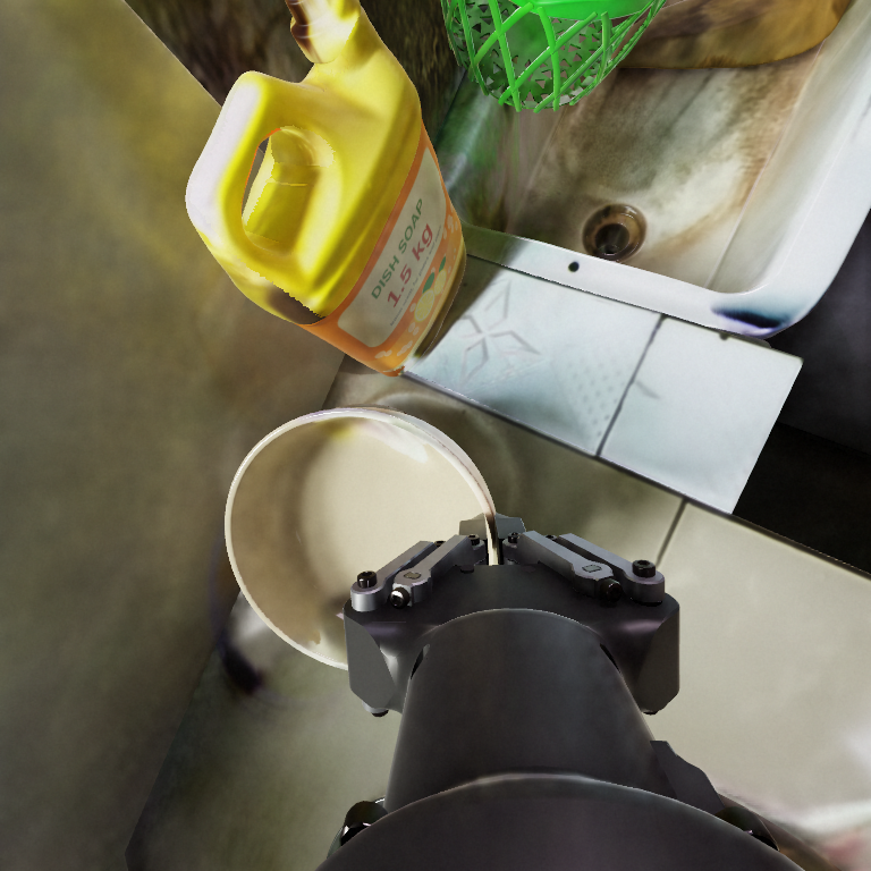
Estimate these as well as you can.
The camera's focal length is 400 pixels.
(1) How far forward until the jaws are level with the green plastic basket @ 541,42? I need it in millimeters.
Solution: 91 mm
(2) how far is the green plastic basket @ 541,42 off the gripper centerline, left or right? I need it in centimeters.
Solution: right 3.6 cm
